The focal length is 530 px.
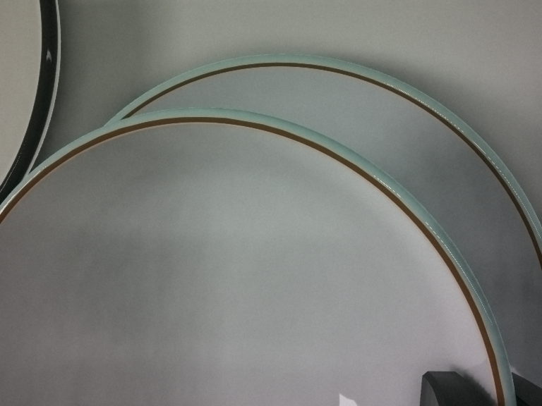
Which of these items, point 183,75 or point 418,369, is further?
point 183,75

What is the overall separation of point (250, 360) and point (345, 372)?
0.090 ft

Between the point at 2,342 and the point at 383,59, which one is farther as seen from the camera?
the point at 383,59

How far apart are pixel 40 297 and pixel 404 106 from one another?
121 mm

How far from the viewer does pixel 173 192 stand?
14.0 centimetres

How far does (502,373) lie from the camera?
97 mm

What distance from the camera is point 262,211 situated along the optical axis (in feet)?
0.455

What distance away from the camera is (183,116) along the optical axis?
11.1 cm

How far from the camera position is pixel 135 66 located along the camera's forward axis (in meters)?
0.203

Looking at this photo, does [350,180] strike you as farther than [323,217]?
No

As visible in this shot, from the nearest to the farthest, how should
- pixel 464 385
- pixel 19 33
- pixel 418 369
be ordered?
pixel 464 385 < pixel 418 369 < pixel 19 33

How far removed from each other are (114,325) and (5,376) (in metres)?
0.030

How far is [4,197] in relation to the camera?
187 millimetres

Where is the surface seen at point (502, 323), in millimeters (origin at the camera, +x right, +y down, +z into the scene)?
(73, 38, 169)

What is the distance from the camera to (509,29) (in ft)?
0.577

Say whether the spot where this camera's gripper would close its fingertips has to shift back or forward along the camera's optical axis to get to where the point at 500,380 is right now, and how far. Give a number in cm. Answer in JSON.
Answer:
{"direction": "back", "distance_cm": 2.0}

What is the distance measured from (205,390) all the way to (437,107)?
0.109 m

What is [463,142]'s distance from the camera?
0.162m

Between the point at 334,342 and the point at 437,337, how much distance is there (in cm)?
3.0

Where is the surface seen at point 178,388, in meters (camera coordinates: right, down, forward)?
(-0.027, 0.054, 0.153)

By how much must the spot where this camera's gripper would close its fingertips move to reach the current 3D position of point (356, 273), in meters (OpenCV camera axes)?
(-0.022, -0.027, 0.016)

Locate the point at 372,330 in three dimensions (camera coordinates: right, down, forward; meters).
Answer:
(0.026, 0.032, 0.134)

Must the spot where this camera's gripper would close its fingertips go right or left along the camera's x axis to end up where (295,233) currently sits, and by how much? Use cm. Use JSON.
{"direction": "left", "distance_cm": 3.7}

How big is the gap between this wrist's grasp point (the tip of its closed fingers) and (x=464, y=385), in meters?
0.016

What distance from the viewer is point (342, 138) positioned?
0.179m

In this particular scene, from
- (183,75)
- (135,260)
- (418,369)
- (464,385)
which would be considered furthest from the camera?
(183,75)

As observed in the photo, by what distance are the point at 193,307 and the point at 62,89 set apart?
11.2 cm
